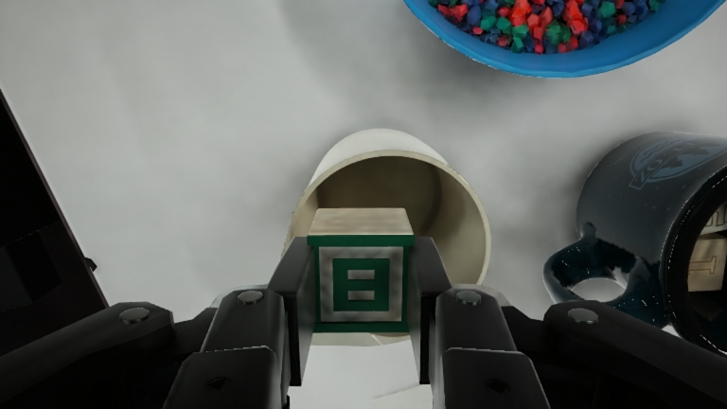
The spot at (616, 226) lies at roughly 232 mm from the camera.
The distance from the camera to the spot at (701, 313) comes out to 235 mm.
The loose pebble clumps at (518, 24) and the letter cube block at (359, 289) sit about 151 mm from each other.
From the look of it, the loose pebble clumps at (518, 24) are 204 mm from the camera.
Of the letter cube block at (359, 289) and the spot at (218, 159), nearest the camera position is the letter cube block at (359, 289).
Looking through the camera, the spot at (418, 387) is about 307 mm away.
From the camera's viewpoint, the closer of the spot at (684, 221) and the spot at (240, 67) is the spot at (684, 221).
